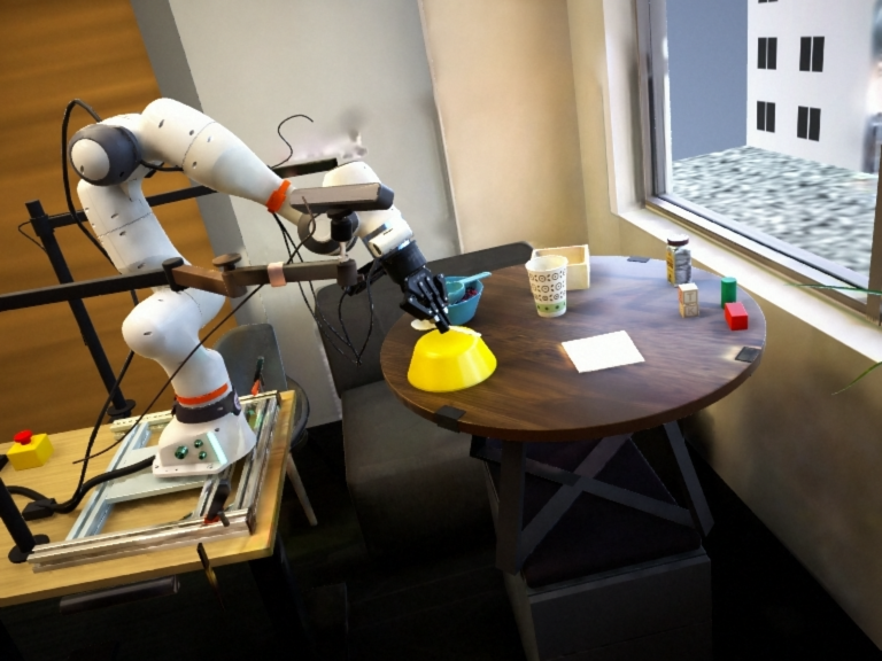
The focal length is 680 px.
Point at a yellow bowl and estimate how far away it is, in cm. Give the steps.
Position in the image: (430, 364)
Edges: (411, 360), (495, 360)
Size in the image = 495 - 411 = 84 px
Actual size ≈ 16.1 cm
Depth = focal length · actual size / size in the image = 680 · 16.1 / 84 = 130.3 cm
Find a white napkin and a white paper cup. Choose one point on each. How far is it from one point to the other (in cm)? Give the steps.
White napkin: pixel (600, 350), depth ≈ 126.9 cm
White paper cup: pixel (551, 288), depth ≈ 140.3 cm
Gap in the image plane ≈ 14.2 cm
Depth gap = 140.3 - 126.9 = 13.4 cm
Total distance = √(gap in the image plane² + depth gap²) = √(14.2² + 13.4²) = 19.5 cm
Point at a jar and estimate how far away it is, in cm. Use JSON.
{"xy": [678, 258], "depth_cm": 144.0}
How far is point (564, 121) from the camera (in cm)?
291.7
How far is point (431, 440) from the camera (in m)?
2.217
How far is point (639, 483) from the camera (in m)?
1.548
